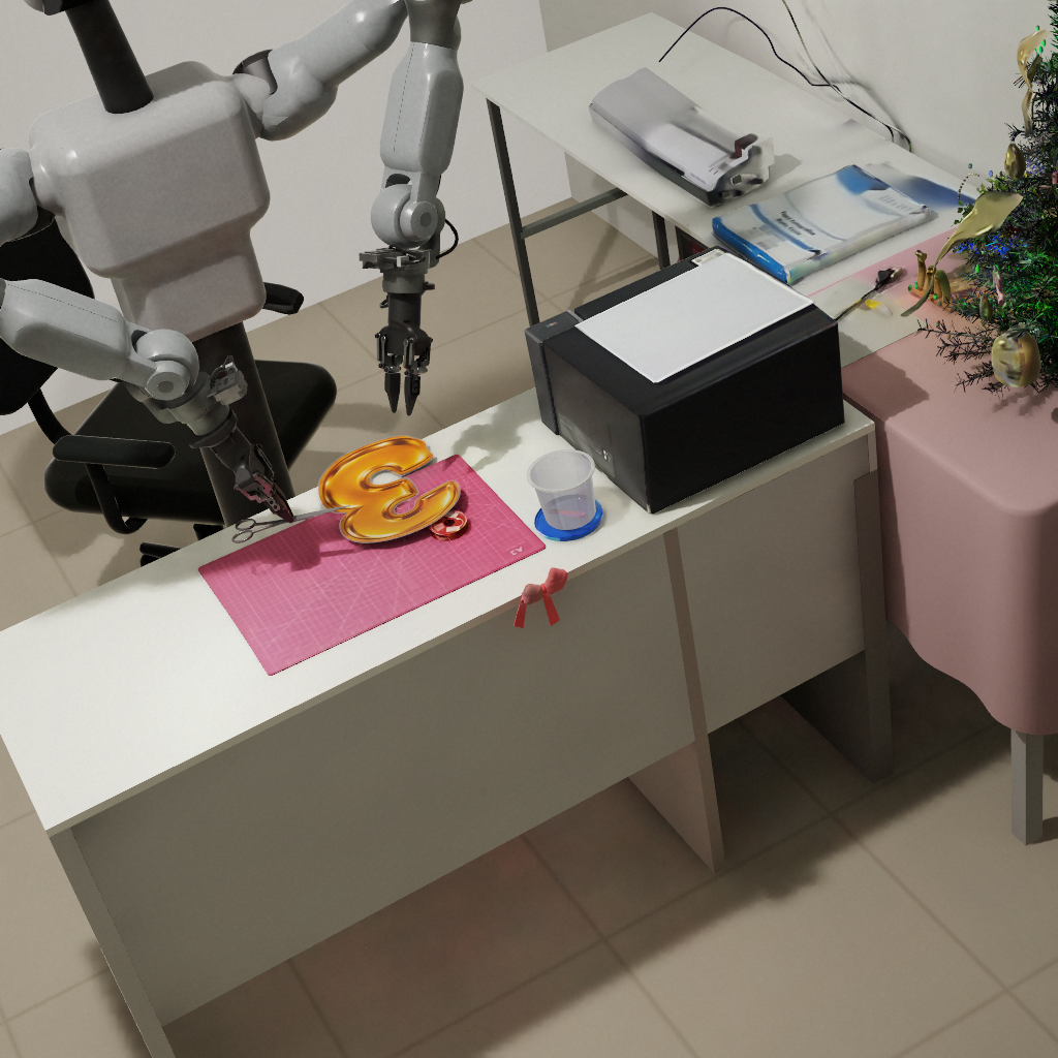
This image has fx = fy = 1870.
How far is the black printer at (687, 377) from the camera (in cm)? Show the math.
Physical size ≈ 46.1 cm
Opposite edges: (558, 434), (828, 316)
Size in the image = √((828 - 558)² + (434 - 316)²) = 295 px
Depth = focal length · physical size / size in the image = 1870 · 46.1 / 295 = 292.2 cm
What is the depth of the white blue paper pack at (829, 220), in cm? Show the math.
Physical size ≈ 32.6 cm
Opposite edges: (741, 255), (901, 192)
Size in the image = √((901 - 741)² + (255 - 192)²) = 172 px
Depth = focal length · physical size / size in the image = 1870 · 32.6 / 172 = 354.4 cm
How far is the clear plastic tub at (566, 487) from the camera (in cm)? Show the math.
Physical size ≈ 12.1 cm
Opposite edges: (560, 449), (562, 530)
Size in the image = √((562 - 560)² + (530 - 449)²) = 81 px
Depth = focal length · physical size / size in the image = 1870 · 12.1 / 81 = 279.3 cm
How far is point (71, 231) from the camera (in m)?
2.772
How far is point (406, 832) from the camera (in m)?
2.811
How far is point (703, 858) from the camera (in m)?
3.254
